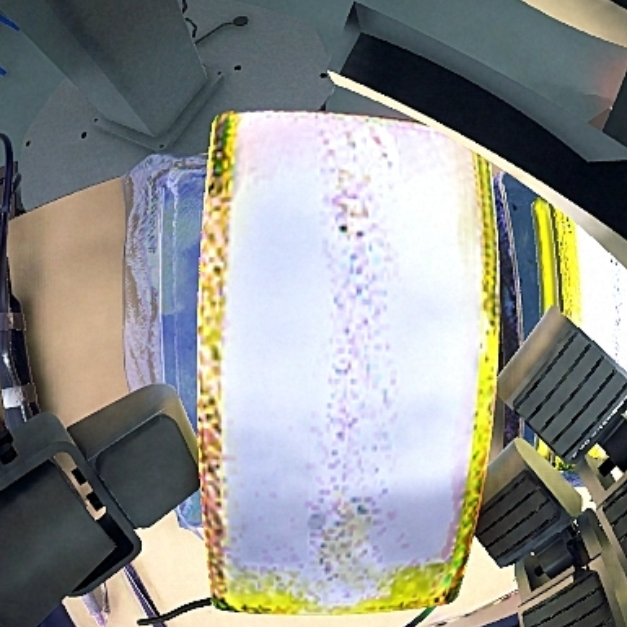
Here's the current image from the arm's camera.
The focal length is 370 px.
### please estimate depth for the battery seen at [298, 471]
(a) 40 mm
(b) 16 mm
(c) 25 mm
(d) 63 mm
(d) 63 mm

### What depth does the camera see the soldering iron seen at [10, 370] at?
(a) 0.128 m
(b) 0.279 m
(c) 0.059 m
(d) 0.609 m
(a) 0.128 m

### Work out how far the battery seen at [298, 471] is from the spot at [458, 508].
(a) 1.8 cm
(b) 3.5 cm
(b) 3.5 cm

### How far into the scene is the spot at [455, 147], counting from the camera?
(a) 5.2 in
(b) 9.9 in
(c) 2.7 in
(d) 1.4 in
(c) 2.7 in

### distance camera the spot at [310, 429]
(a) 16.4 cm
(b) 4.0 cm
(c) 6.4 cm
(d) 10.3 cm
(c) 6.4 cm

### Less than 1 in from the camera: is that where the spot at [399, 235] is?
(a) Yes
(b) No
(b) No

